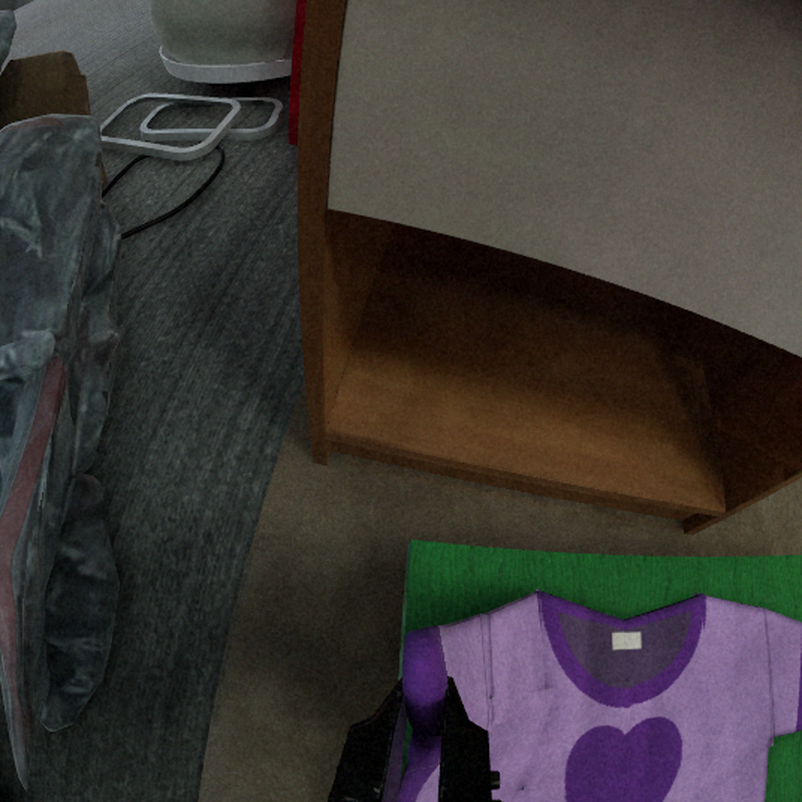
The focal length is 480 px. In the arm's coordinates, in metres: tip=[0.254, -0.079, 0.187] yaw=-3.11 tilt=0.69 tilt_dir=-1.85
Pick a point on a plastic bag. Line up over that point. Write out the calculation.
Plastic bag: pixel (74, 647)
Going straight down, the gripper lands at: (377, 666)
Error right in the image ≈ -0.245 m
Error up in the image ≈ -0.026 m, ignoring height (the point only appears above the landing spot because of the viewpoint)
Image right, in the arm's axes = (cos(yaw), sin(yaw)) = (cos(-3.11), sin(-3.11)) = (-1.000, -0.032)
Image up, in the arm's axes = (-sin(yaw), cos(yaw)) = (0.032, -1.000)
Move = error right × image right + error up × image up = -0.245 × (-1.000, -0.032) + (-0.026) × (0.032, -1.000) = (0.244, 0.034) m
Target = tip + move = (0.254, -0.079) + (0.244, 0.034) = (0.498, -0.045) m
Distance to move = √(0.244² + 0.034²) = 0.246 m
Already lined up (within 0.02 m)? 0.246 ≥ 0.02, so no
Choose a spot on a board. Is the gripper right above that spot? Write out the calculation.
Board: pixel (793, 584)
Going straight down, the gripper lands at: (377, 666)
Error right in the image ≈ 0.379 m
Error up in the image ≈ 0.046 m
Image right, in the arm's axes = (cos(yaw), sin(yaw)) = (cos(-3.11), sin(-3.11)) = (-1.000, -0.032)
Image up, in the arm's axes = (-sin(yaw), cos(yaw)) = (0.032, -1.000)
Move = error right × image right + error up × image up = 0.379 × (-1.000, -0.032) + 0.046 × (0.032, -1.000) = (-0.378, -0.058) m
Target = tip + move = (0.254, -0.079) + (-0.378, -0.058) = (-0.124, -0.137) m
Distance to move = √((-0.378)² + (-0.058)²) = 0.382 m
Lined up (within 0.02 m)? 0.382 ≥ 0.02, so no
